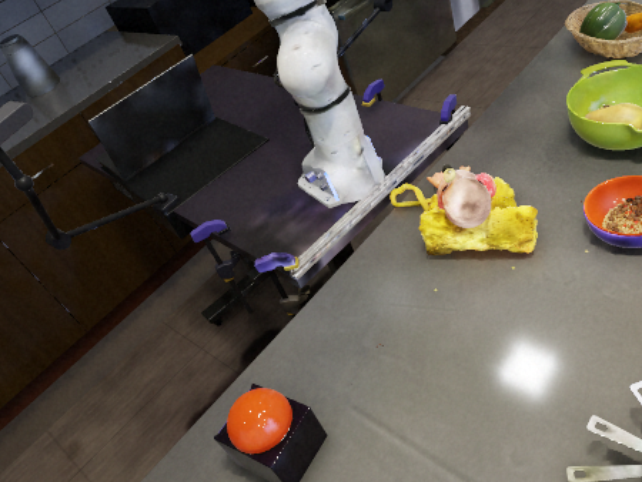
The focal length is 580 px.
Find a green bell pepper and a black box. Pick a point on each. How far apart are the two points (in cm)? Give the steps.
Green bell pepper: pixel (599, 20), depth ≈ 122.7 cm
Black box: pixel (258, 432), depth ≈ 72.0 cm
Offset in the image plane ≈ 97.5 cm
Depth offset = 122.7 - 72.0 = 50.7 cm
Total distance = sqrt(offset in the image plane^2 + depth offset^2) = sqrt(97.5^2 + 50.7^2) = 109.9 cm
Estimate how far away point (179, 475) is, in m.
0.835
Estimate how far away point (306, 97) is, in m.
1.080
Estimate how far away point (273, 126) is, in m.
1.664
